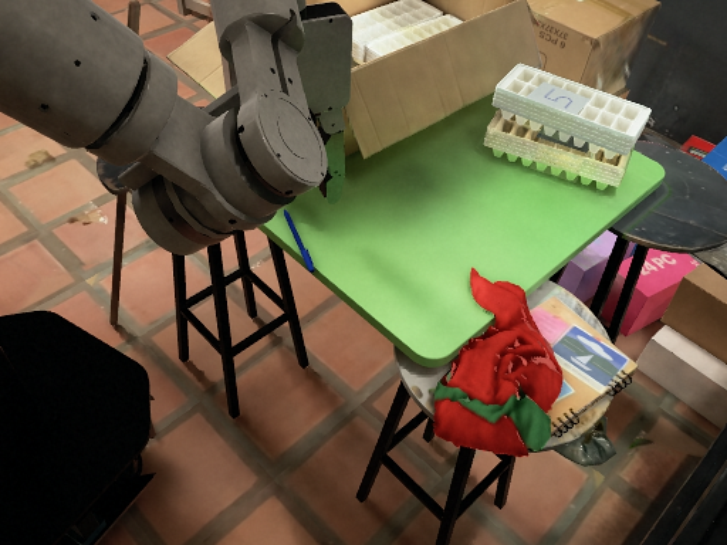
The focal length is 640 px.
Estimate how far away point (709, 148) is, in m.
2.085
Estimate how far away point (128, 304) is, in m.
1.772
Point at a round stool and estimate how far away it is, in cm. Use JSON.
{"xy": [415, 375], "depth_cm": 88.6}
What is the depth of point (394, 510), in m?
1.416
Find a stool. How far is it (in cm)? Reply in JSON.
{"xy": [296, 328], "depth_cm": 153.7}
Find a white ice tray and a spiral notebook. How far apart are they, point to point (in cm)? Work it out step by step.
White ice tray: pixel (618, 119), depth ≈ 105.3 cm
Spiral notebook: pixel (587, 379), depth ≈ 87.5 cm
Gap in the image plane ≈ 41.3 cm
Depth gap = 105.3 - 87.5 = 17.8 cm
Straight-line distance = √(gap in the image plane² + depth gap²) = √(41.3² + 17.8²) = 45.0 cm
